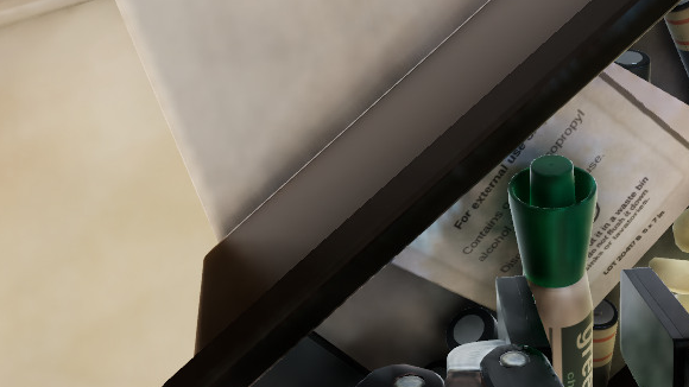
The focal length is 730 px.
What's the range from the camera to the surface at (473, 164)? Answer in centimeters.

It's roughly 10.5 cm from the lens.

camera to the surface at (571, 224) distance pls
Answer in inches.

I'd estimate 5.8 in.

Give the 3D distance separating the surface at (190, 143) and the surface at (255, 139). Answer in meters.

Around 0.013 m.

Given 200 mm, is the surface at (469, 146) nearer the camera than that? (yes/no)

Yes

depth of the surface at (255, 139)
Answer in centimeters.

Estimated at 15.0 cm.

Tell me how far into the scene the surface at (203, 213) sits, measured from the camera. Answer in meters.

Estimated at 0.582 m.

